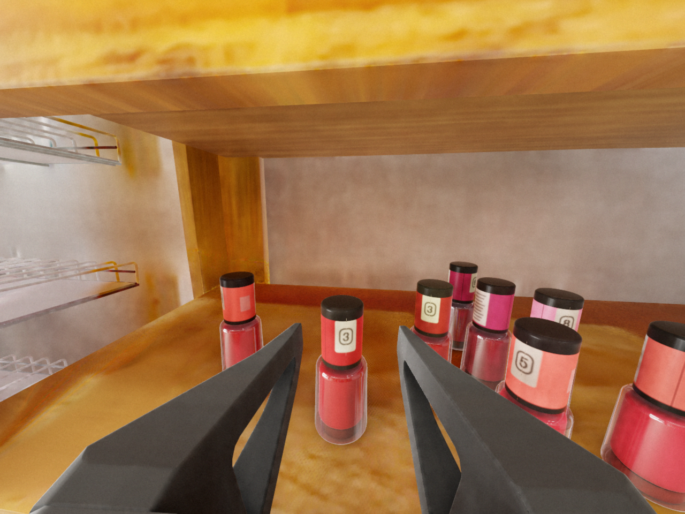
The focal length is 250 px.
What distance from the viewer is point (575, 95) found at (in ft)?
0.53

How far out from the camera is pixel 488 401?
5.6 centimetres

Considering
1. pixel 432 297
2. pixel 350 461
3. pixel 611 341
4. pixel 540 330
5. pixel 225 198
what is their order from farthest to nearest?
pixel 225 198, pixel 611 341, pixel 432 297, pixel 350 461, pixel 540 330

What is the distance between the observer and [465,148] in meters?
0.32

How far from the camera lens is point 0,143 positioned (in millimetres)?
204

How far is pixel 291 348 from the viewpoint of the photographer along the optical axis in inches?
3.73

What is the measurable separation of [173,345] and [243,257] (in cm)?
20.4

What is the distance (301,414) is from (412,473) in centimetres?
6.6

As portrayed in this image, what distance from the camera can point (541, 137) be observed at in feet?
0.87

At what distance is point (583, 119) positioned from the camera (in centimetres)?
20.8

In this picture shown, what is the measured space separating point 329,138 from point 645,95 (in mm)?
237

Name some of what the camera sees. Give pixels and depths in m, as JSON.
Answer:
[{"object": "red nail polish bottle", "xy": [340, 420], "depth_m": 0.126}]

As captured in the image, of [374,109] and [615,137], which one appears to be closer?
[374,109]

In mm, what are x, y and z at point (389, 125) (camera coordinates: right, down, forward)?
(43, -118, 225)

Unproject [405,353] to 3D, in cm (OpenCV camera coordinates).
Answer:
(2.4, 3.7, 9.5)

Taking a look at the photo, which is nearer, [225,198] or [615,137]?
[615,137]

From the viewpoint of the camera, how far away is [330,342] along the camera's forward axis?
12.3 cm

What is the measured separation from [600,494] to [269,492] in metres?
0.08
